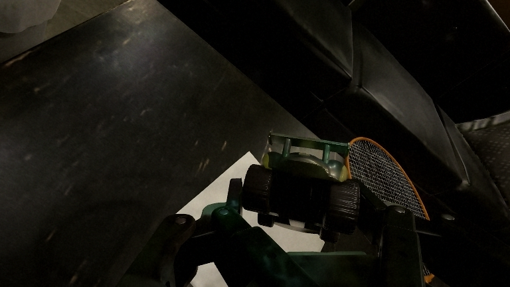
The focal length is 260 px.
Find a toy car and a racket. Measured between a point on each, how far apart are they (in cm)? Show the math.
Toy car: pixel (322, 188), depth ≈ 14.2 cm
Racket: pixel (410, 183), depth ≈ 64.1 cm
Difference in the image plane ≈ 35.4 cm
Depth difference = 64.1 - 14.2 = 49.9 cm
Total distance = sqrt(difference in the image plane^2 + depth difference^2) = sqrt(35.4^2 + 49.9^2) = 61.2 cm
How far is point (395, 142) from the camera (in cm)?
86.1
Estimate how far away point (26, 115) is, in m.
0.22
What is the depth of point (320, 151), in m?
0.46
